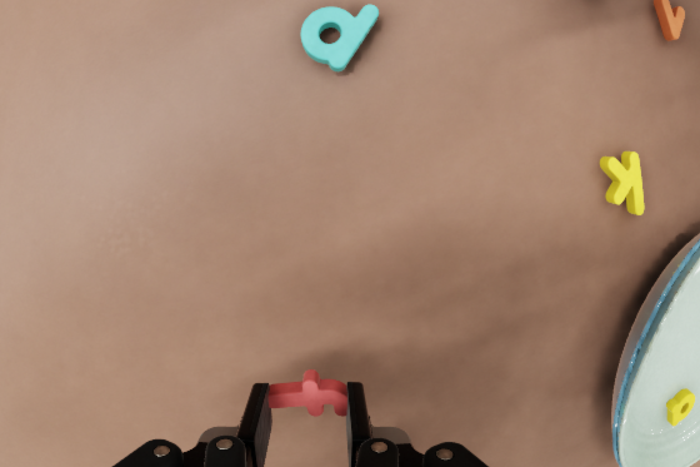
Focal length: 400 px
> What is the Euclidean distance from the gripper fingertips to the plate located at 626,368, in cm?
My estimate: 16.9 cm.
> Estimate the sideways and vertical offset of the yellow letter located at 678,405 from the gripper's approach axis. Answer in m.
You'd move 0.253 m right and 0.049 m down.
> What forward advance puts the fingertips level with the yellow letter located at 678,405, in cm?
2.5 cm.
